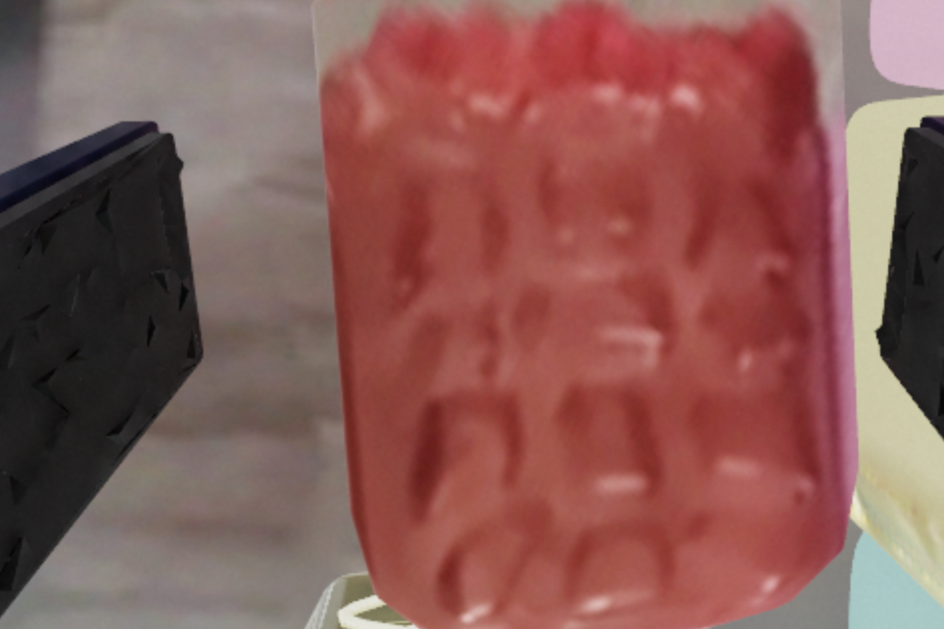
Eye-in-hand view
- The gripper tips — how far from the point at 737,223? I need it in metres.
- About 0.022 metres straight-line.
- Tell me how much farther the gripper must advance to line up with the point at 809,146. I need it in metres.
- 0.009 metres along the approach axis.
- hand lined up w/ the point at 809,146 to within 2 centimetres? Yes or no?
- No
